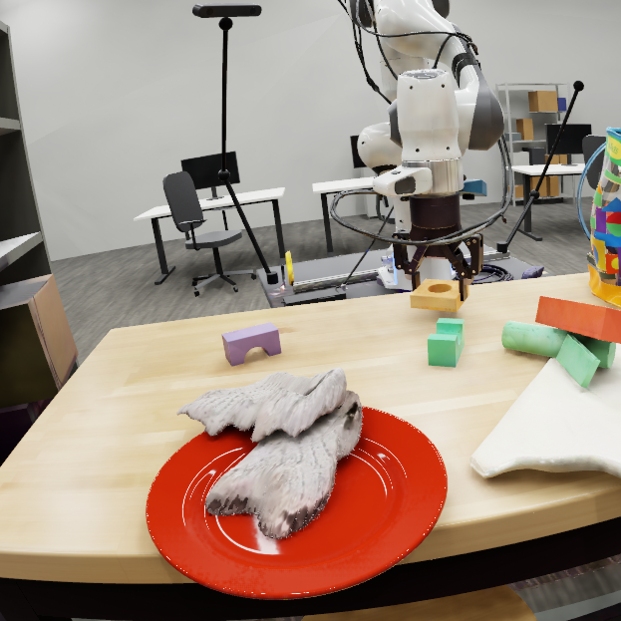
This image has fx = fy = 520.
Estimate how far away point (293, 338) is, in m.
0.80
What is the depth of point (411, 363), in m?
0.67
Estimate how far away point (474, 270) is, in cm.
73.4
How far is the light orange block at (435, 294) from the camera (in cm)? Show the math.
Physical size ≈ 7.6 cm
Edges: (411, 293), (460, 296)
Size in the image = √((460 - 411)² + (296 - 293)²) = 49 px
Distance = focal length × physical size / size in the image = 520 × 7.6 / 49 = 80.7 cm
